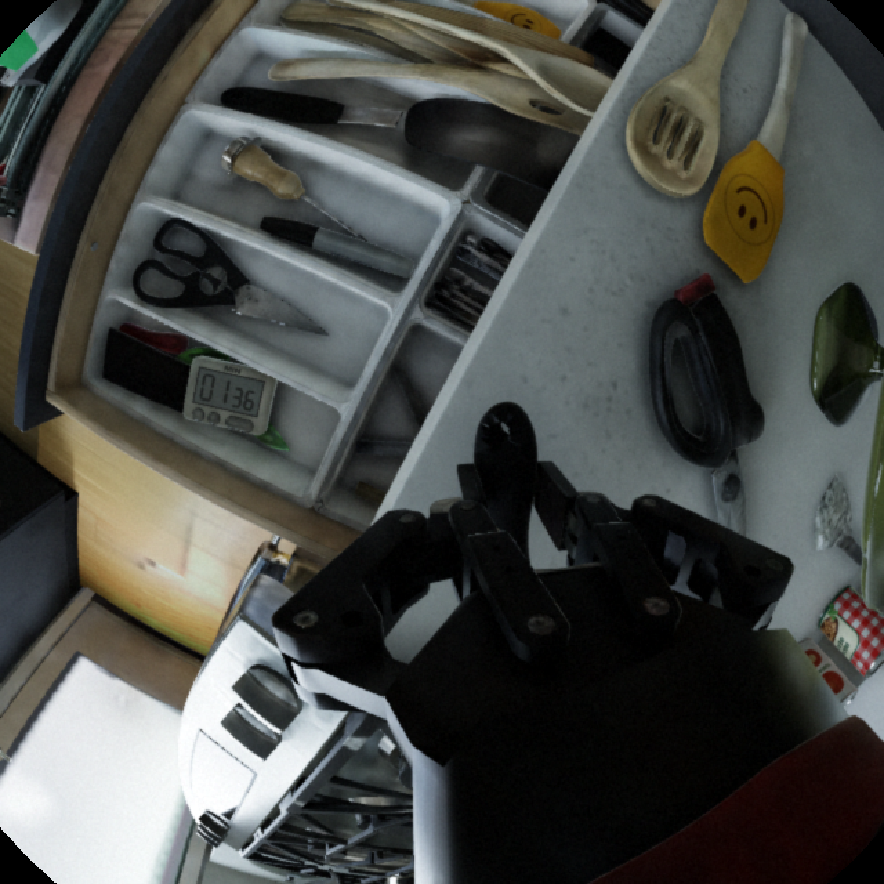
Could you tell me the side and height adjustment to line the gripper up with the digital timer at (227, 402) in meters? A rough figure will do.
Move 0.21 m to the left and 0.00 m up to align with the digital timer at (227, 402).
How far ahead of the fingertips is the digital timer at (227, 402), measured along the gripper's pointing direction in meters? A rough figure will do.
Still 0.18 m.
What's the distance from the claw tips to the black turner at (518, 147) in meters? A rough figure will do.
Distance is 0.26 m.
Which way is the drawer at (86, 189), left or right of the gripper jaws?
That's left.
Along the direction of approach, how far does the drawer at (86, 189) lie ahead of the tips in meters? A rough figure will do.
0.10 m more.
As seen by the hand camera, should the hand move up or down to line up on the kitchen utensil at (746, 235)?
Nudge it up.
